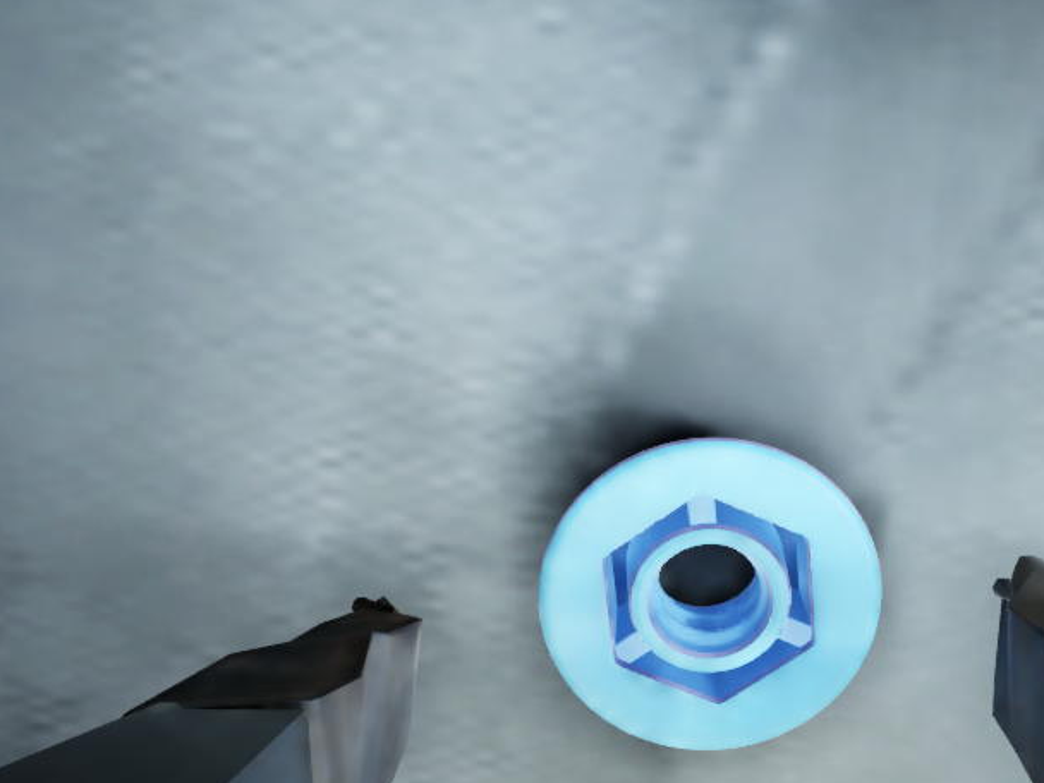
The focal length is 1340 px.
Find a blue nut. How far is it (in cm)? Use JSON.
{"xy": [746, 689], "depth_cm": 13.8}
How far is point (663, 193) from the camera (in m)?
0.13
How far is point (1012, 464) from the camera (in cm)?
14.3
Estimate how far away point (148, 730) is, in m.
0.09
